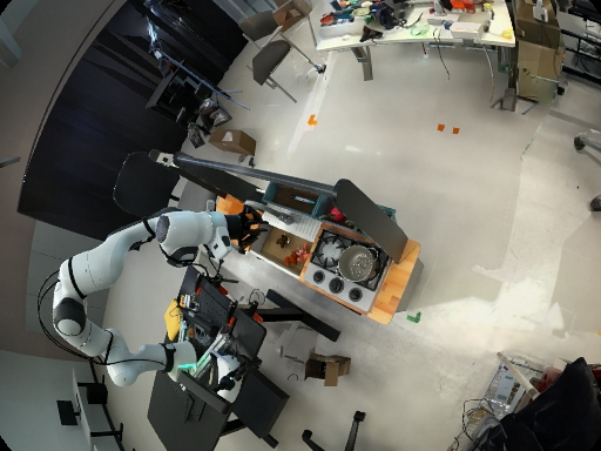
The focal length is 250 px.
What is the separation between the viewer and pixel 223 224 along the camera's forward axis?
2.119 feet

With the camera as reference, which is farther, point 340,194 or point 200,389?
point 200,389

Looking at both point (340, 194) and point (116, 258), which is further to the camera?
point (116, 258)

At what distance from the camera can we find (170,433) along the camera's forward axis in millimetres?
965

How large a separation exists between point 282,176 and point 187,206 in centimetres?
153.9

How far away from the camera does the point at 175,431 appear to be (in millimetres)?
948

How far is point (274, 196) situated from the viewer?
1.009m

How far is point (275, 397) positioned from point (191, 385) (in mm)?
1046

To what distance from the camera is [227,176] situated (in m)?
0.982

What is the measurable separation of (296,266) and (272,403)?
38.50 inches

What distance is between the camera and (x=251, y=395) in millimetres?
1417

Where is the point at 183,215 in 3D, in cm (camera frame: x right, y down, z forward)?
(-28.5, -2.4, 57.2)

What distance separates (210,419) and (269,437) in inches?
33.37

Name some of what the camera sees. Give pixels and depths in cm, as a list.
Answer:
- divided planter box (318, 209): 82.4 cm
- carton (315, 364): 126.2 cm
- grey pot (345, 258): 83.3 cm

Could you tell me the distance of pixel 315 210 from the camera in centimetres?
82.2

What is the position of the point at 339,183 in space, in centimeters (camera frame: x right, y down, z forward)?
(6.0, -6.4, 37.8)

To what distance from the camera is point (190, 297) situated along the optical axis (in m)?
1.036

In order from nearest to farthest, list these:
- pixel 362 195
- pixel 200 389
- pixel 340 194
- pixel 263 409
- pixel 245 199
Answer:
pixel 340 194 < pixel 362 195 < pixel 200 389 < pixel 245 199 < pixel 263 409
